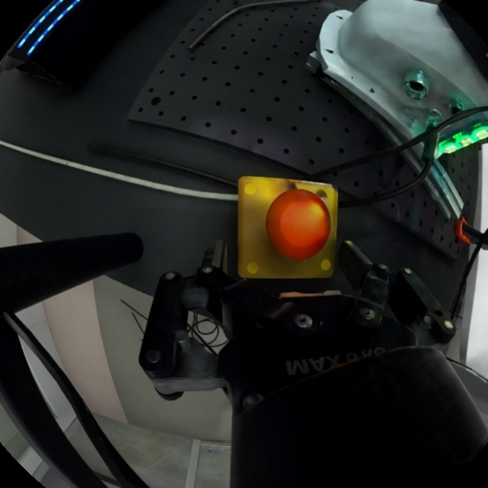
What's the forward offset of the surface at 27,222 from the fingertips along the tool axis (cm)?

4.1 cm

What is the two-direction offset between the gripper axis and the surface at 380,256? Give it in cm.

12.1 cm right, 2.9 cm down

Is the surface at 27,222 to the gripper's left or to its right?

left

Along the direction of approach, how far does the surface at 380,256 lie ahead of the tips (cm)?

2.6 cm

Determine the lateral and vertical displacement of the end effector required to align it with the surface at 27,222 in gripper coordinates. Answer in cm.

32.8 cm left, 1.6 cm up

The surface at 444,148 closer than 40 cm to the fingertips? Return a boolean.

true

